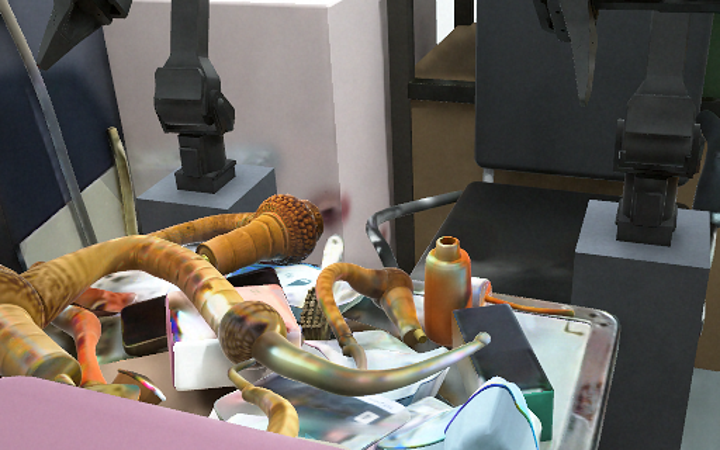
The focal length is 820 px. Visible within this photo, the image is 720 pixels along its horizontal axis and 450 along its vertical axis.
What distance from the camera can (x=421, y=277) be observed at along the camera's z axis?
4.277 feet

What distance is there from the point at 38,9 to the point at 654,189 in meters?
1.131

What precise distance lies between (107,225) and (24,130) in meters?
0.314

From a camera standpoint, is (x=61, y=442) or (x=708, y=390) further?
(x=708, y=390)

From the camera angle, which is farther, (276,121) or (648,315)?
(276,121)

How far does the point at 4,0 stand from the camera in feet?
4.517

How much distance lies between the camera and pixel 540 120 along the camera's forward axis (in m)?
1.551

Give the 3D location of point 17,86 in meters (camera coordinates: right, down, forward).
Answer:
(-0.607, -0.246, 1.449)

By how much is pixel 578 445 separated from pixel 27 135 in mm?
1195

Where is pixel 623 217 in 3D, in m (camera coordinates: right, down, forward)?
(0.299, -0.009, 0.927)

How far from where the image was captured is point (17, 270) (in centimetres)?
150.7

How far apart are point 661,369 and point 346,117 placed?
812mm

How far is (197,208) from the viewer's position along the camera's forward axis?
42.37 inches

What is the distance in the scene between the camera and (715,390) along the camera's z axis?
168.9 centimetres

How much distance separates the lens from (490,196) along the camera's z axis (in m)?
1.553

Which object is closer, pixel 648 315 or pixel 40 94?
pixel 648 315

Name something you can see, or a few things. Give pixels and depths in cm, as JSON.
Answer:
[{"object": "small pipe", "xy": [388, 280], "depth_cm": 80.2}, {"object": "large yellow brown pipe", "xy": [45, 359], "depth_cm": 62.4}, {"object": "open orange bottle", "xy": [442, 262], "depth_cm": 73.5}]

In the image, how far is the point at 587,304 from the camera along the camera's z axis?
937 millimetres
